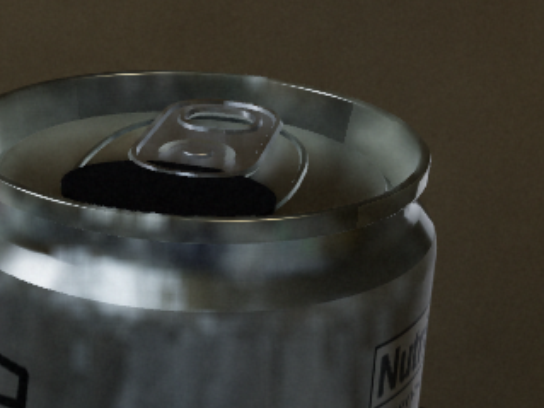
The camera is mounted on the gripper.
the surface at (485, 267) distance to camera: 1247 millimeters.
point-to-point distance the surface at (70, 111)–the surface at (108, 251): 44 millimeters.
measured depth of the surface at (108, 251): 123 millimeters.
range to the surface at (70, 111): 163 millimeters.
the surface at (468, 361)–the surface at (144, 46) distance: 495 millimeters.
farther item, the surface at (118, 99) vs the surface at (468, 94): The surface at (468, 94).
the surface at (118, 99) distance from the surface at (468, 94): 1024 millimeters.
